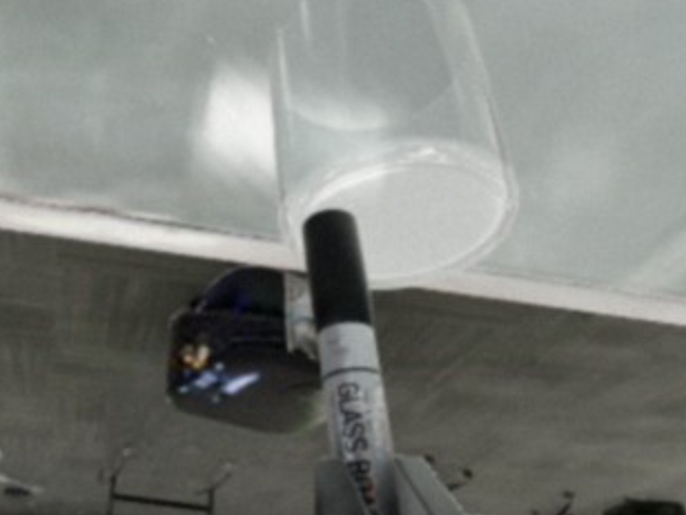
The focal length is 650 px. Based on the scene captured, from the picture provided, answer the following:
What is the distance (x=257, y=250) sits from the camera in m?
0.376

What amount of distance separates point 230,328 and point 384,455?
1979 mm

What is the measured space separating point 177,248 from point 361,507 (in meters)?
0.258

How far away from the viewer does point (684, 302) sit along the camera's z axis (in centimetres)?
46.3

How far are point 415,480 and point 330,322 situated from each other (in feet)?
0.158

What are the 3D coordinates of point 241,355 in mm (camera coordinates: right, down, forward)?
(-330, 312, 2051)

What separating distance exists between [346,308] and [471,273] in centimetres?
24.3

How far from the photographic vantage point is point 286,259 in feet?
1.266

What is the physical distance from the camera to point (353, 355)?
176 mm

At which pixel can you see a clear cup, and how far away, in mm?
(410, 130), 195 mm

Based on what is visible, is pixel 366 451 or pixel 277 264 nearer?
pixel 366 451

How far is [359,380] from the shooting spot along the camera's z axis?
17.2 cm

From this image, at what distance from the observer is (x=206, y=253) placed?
0.373 metres

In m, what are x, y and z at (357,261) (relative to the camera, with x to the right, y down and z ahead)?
(0.003, 0.001, 0.192)

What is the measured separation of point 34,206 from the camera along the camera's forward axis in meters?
0.324

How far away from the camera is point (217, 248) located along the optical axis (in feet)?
1.216

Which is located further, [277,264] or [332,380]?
[277,264]

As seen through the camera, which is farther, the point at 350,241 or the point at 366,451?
the point at 350,241
